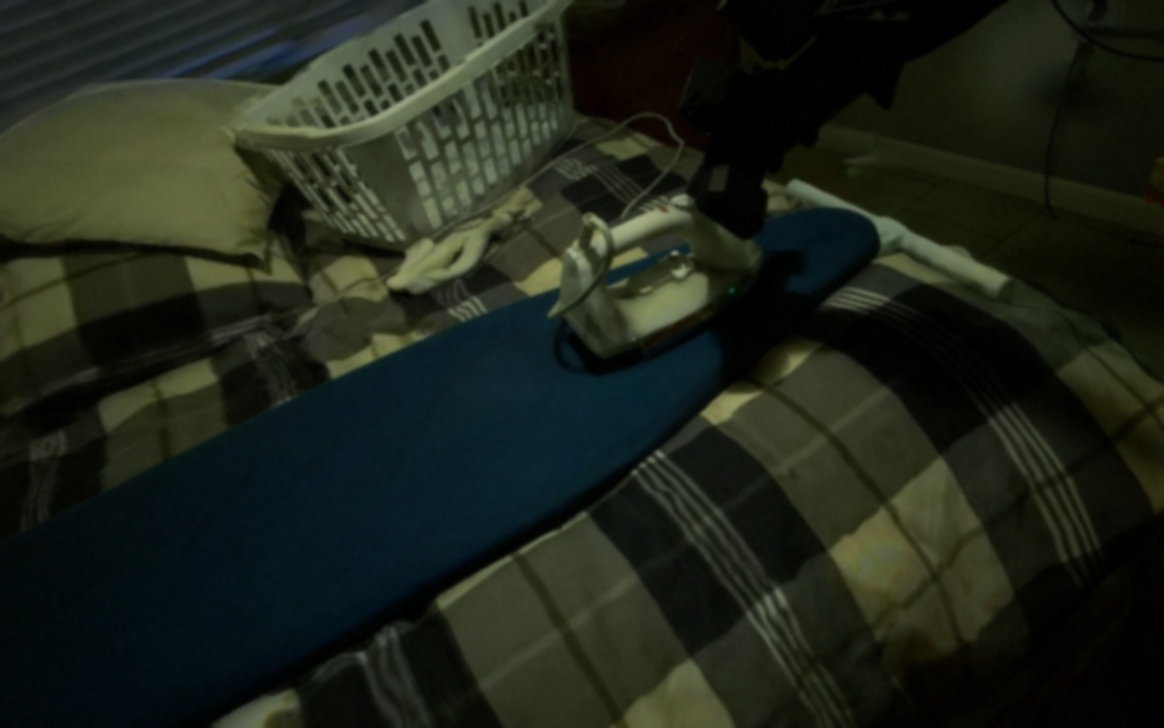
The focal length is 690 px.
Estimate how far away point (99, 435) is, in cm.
94.8
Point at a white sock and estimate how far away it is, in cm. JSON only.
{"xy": [481, 241], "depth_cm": 102.7}
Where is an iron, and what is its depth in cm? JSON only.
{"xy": [670, 303], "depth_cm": 73.4}
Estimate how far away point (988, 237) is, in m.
1.86
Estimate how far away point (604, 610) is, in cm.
57.1
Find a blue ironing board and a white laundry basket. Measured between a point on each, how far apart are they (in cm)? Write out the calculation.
Blue ironing board: pixel (441, 466), depth ~ 68.5 cm
White laundry basket: pixel (470, 150), depth ~ 143.3 cm
Gap across the image ~ 55.0 cm
Depth gap = 143.3 - 68.5 = 74.8 cm
Total distance = sqrt(gap across the image**2 + depth gap**2) = sqrt(55.0**2 + 74.8**2) = 92.8 cm
